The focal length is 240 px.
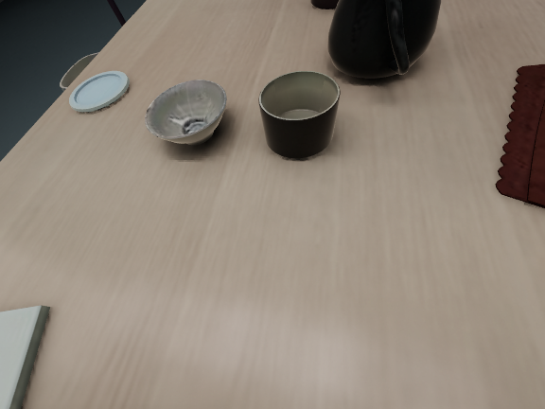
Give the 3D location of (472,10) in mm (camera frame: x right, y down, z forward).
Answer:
(214, -210, 284)

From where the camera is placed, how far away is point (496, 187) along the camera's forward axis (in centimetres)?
17.2

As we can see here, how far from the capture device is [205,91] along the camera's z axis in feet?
0.731

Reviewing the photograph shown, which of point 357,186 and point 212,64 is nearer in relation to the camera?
point 357,186

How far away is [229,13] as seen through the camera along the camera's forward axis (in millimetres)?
355

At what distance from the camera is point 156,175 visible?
206 millimetres

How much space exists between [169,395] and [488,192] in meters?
0.229

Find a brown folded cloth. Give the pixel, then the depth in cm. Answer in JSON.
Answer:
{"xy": [518, 173], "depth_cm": 17.5}

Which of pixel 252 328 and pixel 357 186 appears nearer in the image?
pixel 252 328

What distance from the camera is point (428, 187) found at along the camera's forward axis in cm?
17.7

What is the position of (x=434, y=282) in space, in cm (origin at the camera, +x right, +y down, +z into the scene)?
(9.0, 4.4, 14.6)

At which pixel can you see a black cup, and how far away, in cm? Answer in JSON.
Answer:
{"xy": [294, 100], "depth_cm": 21.5}

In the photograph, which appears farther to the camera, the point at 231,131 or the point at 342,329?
the point at 231,131

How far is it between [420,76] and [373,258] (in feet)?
0.619

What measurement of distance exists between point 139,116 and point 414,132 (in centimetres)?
26.6

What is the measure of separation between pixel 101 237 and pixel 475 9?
0.438 m

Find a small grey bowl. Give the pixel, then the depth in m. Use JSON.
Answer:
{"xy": [198, 116], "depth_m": 0.229}

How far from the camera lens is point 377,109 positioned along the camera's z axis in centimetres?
22.1

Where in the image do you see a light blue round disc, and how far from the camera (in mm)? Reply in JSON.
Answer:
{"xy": [103, 97], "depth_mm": 273}

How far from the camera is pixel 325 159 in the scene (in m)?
0.198

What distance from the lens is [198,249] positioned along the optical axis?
0.167 metres
